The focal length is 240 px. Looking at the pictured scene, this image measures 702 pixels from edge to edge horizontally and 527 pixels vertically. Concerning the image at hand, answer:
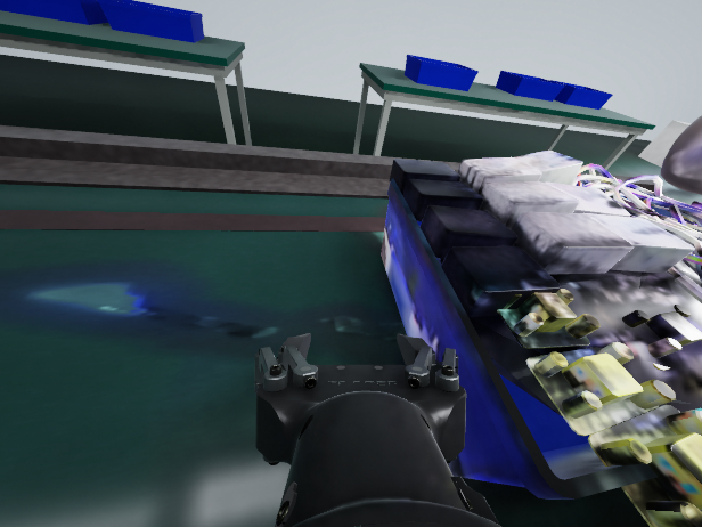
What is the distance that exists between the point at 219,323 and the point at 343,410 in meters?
0.214

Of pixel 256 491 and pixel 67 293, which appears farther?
pixel 67 293

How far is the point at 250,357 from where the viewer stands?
0.739ft

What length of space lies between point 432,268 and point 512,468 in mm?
120

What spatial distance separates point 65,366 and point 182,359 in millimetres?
85

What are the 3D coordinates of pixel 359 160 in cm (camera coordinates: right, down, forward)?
(1.8, -21.1, 49.8)

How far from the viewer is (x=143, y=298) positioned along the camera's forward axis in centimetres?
25.2

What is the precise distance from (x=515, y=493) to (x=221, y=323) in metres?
0.285

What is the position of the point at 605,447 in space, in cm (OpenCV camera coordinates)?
(12.0, 8.7, 11.3)

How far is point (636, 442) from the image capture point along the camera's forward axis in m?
0.104

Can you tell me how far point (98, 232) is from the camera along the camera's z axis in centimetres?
30.6

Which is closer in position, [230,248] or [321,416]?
[321,416]

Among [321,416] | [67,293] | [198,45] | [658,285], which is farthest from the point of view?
[198,45]

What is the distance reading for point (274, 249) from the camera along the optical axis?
1.075 ft

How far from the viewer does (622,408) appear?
13.1 centimetres

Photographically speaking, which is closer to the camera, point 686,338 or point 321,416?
point 321,416

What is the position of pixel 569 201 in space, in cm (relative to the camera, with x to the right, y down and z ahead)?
(18.7, -5.3, 20.6)

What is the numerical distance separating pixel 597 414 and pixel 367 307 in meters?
0.193

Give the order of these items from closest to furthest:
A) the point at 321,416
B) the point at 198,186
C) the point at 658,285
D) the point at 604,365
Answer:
the point at 321,416, the point at 604,365, the point at 658,285, the point at 198,186

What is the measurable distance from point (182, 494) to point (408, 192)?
293 millimetres

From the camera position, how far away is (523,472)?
10.9 cm

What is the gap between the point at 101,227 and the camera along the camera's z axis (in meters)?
0.311

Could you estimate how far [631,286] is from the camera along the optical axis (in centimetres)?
19.3
